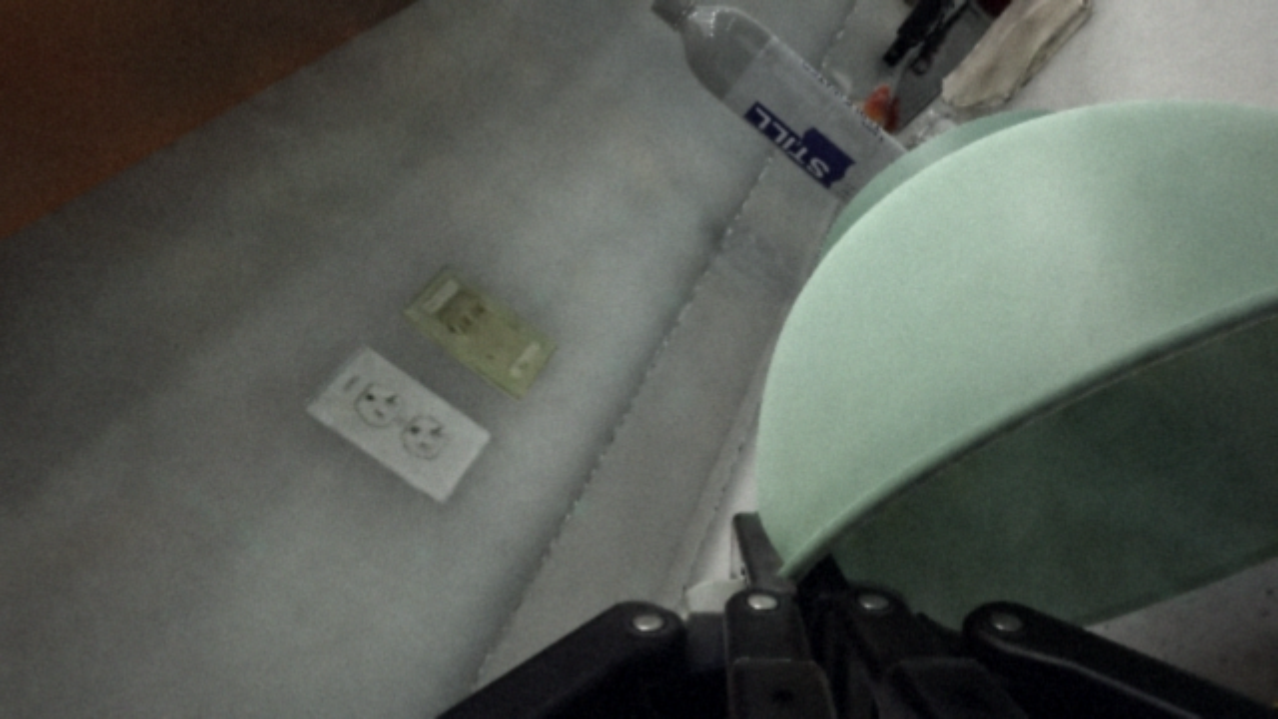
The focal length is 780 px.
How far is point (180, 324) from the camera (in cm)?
51.5
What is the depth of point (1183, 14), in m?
0.495
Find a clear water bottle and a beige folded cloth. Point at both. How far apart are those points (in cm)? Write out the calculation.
Clear water bottle: at (729, 44), depth ≈ 68.0 cm
Beige folded cloth: at (1027, 34), depth ≈ 67.7 cm
Offset across the image ≈ 25.7 cm
Depth offset = 68.0 - 67.7 = 0.3 cm
Distance = sqrt(offset across the image^2 + depth offset^2) = sqrt(25.7^2 + 0.3^2) = 25.7 cm
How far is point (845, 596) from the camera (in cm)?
12.4
